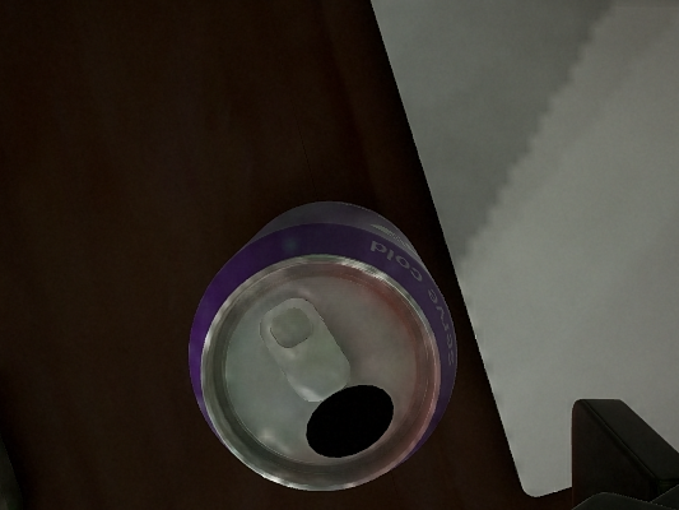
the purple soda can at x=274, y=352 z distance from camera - 224 mm.
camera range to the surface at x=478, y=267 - 335 mm.
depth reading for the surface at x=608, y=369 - 338 mm.
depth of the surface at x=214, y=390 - 228 mm.
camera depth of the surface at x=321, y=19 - 334 mm.
